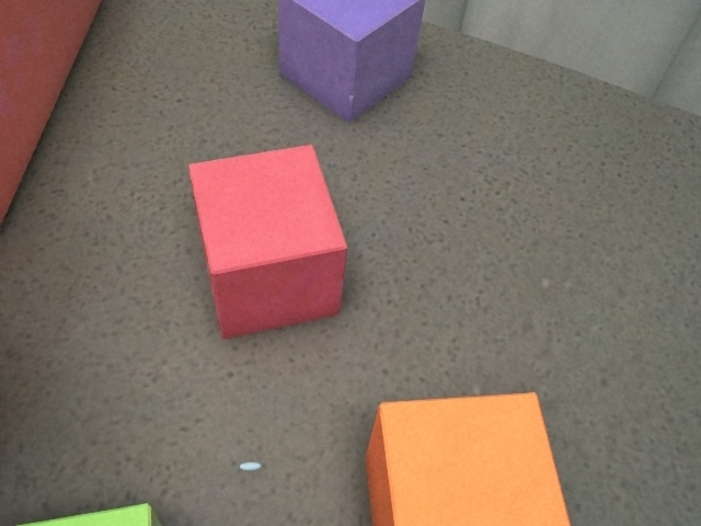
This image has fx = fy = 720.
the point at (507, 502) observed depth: 23 centimetres.
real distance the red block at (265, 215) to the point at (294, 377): 7 centimetres.
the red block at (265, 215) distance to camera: 29 centimetres.
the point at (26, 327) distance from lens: 32 centimetres.
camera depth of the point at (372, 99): 41 centimetres.
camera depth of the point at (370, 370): 32 centimetres.
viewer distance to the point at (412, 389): 32 centimetres.
